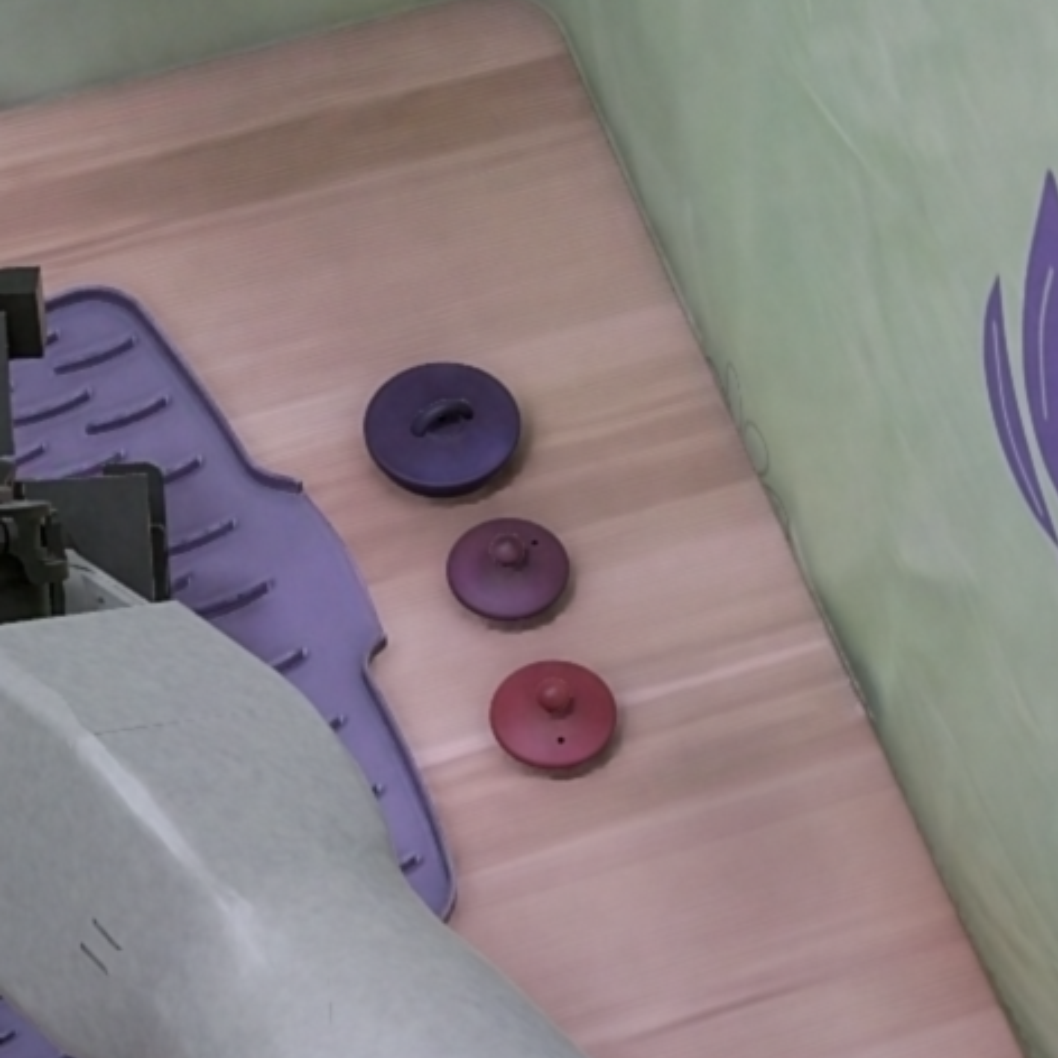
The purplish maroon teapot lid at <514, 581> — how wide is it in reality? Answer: 4 cm
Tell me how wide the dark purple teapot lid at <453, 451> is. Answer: 6 cm
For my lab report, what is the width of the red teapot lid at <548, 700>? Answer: 5 cm
